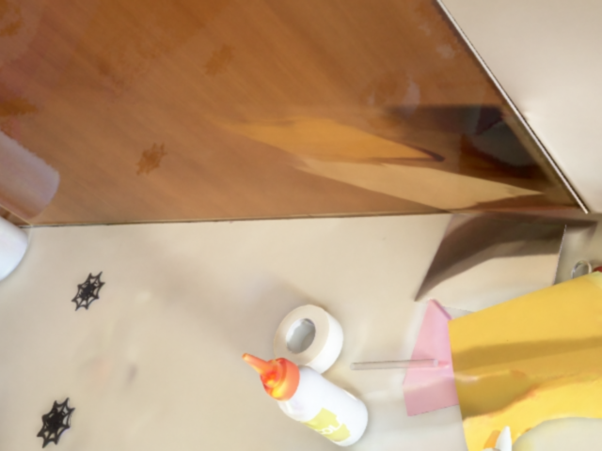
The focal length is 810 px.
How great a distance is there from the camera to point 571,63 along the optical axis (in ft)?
1.764

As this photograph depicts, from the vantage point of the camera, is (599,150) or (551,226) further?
(551,226)

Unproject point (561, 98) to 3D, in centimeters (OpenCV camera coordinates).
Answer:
(18.4, -9.0, 57.3)

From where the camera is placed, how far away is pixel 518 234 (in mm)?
729

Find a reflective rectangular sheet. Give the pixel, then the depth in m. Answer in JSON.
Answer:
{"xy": [520, 264], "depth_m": 0.711}

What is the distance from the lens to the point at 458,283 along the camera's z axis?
74.4 centimetres

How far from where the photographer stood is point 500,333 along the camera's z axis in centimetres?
68.2

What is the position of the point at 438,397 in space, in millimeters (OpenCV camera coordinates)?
(118, 148, 694)

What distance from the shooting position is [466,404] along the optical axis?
670mm

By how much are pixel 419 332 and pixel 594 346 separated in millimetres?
166

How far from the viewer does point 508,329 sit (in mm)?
680

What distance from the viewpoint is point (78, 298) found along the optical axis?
43.87 inches

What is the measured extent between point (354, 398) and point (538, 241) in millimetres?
214

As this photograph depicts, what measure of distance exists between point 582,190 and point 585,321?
0.360 ft

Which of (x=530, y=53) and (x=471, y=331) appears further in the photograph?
(x=471, y=331)

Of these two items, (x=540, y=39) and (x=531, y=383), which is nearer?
(x=540, y=39)

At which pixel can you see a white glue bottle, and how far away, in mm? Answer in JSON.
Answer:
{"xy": [308, 409], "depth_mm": 671}

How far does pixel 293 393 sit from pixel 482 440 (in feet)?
0.511

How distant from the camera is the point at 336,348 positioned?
78.2 centimetres
